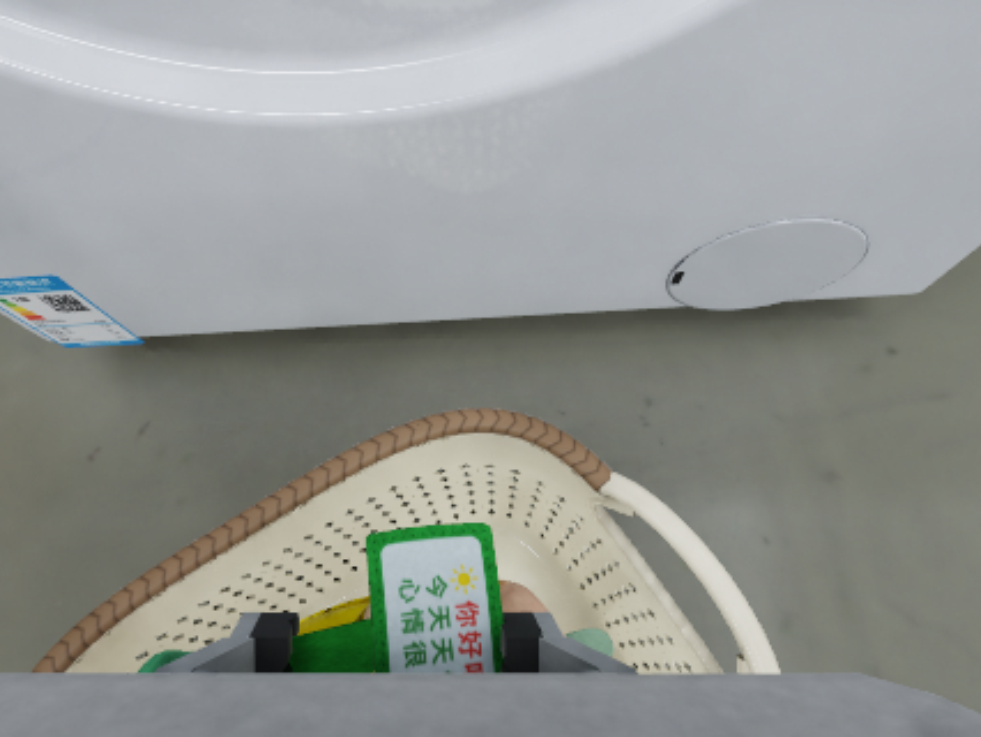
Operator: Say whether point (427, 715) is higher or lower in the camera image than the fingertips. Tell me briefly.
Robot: In the camera image, point (427, 715) appears lower than the fingertips.
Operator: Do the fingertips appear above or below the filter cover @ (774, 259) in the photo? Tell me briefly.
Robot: In the photo, the fingertips are below the filter cover @ (774, 259).
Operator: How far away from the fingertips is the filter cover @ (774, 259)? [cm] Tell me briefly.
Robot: approx 30 cm
